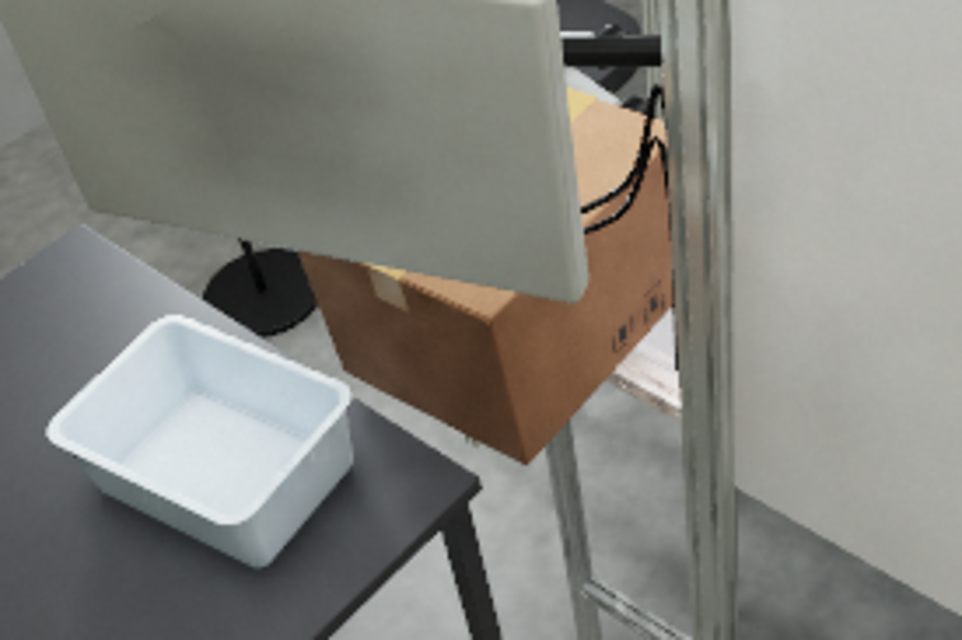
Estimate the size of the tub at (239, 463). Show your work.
Physical span ≈ 30.7 cm
Opposite edges: (98, 375), (328, 490)
Span in pixels = √((328 − 98)² + (490 − 375)²) = 257 px
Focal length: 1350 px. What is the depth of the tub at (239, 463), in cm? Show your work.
Depth = focal length × physical span / span in pixels = 1350 × 30.7 / 257 = 161.3 cm
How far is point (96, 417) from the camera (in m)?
1.59
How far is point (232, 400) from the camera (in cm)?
168.8
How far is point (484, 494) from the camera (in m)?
2.51
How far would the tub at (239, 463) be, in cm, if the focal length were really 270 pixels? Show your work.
Depth = focal length × physical span / span in pixels = 270 × 30.7 / 257 = 32.3 cm
